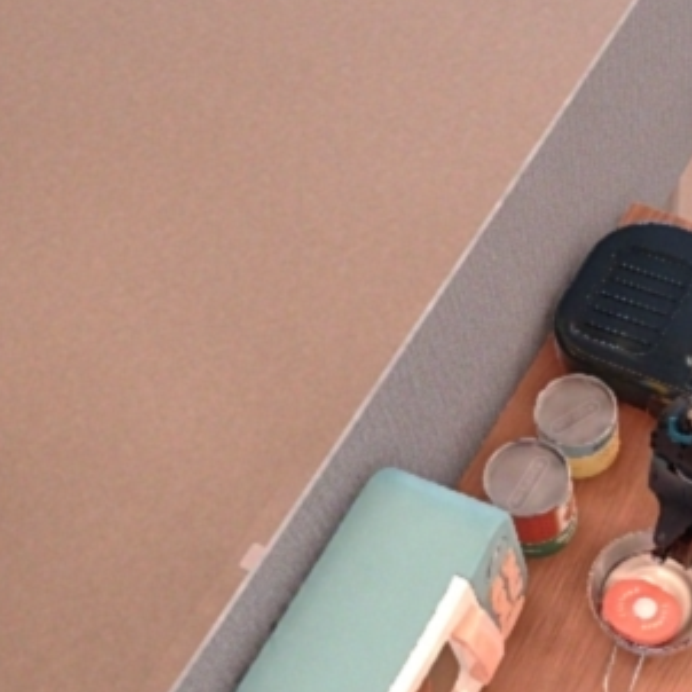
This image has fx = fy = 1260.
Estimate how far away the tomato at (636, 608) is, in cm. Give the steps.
Real size ≈ 6.2 cm
Endpoints: (605, 593), (678, 630)
Size in pixels = √((678 - 605)² + (630 - 593)²) = 82 px
Depth = focal length × real size / size in pixels = 1260 × 6.2 / 82 = 95.3 cm
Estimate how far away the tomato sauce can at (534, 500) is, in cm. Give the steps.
Real size ≈ 9.8 cm
Endpoints: (514, 440), (552, 554)
Size in pixels = √((552 - 514)² + (554 - 440)²) = 120 px
Depth = focal length × real size / size in pixels = 1260 × 9.8 / 120 = 102.9 cm
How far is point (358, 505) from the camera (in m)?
0.87
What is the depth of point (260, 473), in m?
1.90
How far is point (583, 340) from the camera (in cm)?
103.4
